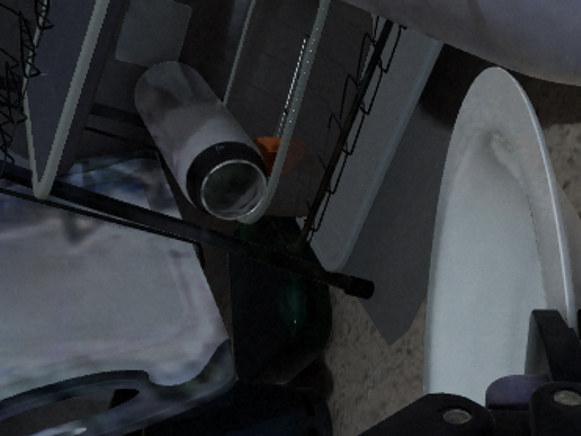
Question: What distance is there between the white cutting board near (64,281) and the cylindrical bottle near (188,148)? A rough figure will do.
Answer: about 14 centimeters

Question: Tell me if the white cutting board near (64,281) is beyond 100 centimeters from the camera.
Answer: nope

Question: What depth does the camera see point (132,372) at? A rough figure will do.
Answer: about 55 centimeters

